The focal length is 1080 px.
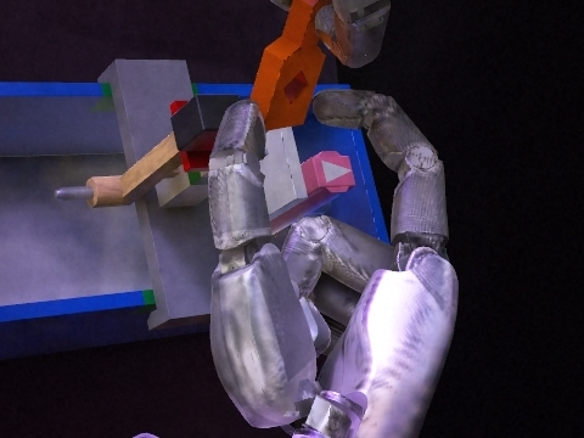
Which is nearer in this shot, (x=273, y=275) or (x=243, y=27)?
(x=273, y=275)

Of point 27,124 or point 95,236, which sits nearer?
point 27,124

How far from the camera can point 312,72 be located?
0.437 metres

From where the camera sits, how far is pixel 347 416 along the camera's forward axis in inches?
15.44

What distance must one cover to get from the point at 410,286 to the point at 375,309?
1.7 centimetres

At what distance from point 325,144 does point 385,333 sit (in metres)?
0.312

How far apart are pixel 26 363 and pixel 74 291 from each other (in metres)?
0.051

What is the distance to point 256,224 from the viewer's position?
39.7 cm

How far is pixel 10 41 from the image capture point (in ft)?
2.296

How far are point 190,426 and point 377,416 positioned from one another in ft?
1.034

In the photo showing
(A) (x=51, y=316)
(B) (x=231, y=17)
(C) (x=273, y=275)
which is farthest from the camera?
(B) (x=231, y=17)

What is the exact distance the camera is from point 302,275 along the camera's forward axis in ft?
1.432

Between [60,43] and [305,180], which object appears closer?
[305,180]

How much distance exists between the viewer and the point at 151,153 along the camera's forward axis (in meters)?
0.532

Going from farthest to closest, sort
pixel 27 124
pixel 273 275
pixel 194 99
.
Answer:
pixel 27 124, pixel 194 99, pixel 273 275

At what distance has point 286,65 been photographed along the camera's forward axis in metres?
0.422

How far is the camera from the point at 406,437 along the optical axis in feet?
1.290

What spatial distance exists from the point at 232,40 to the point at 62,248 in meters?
0.232

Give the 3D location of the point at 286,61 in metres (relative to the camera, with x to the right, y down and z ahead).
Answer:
(-0.002, -0.062, 0.420)

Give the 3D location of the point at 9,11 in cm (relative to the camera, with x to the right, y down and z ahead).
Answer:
(-18.6, -13.6, 70.6)

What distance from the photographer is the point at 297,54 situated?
1.387 ft

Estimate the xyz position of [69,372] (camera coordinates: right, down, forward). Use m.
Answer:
(-0.135, 0.093, 0.651)
